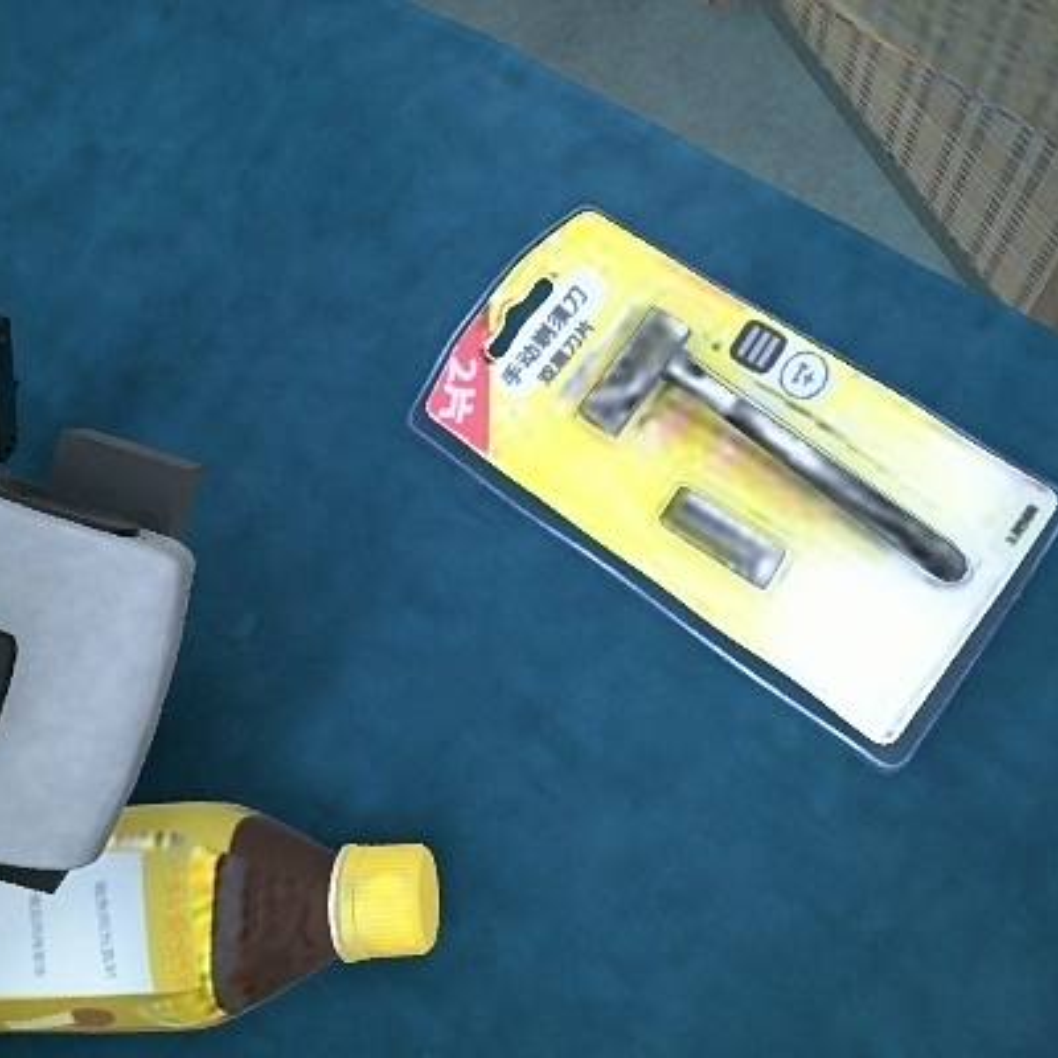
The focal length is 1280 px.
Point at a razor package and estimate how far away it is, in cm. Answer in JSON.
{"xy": [599, 387], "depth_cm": 40.8}
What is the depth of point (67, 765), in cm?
23.1
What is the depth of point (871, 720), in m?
0.39
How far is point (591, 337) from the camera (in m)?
0.43
